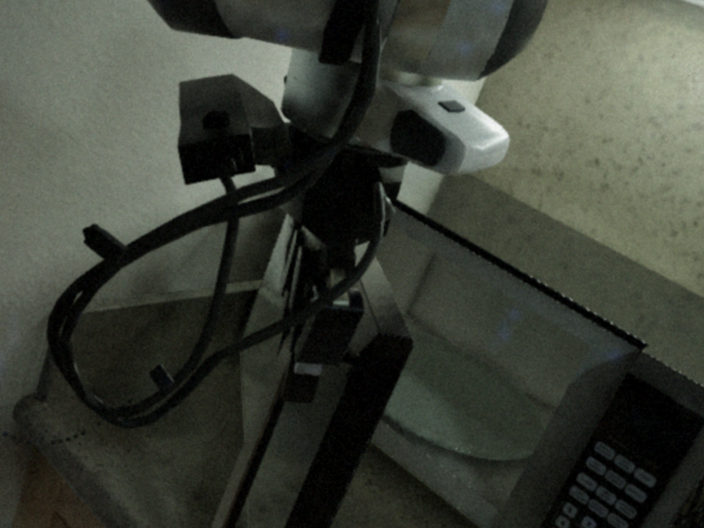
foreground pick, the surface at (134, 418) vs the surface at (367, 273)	surface at (134, 418)
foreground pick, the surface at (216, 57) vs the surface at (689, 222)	surface at (216, 57)
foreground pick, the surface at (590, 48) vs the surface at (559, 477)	surface at (559, 477)
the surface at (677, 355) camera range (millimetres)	668
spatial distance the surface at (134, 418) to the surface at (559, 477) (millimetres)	492
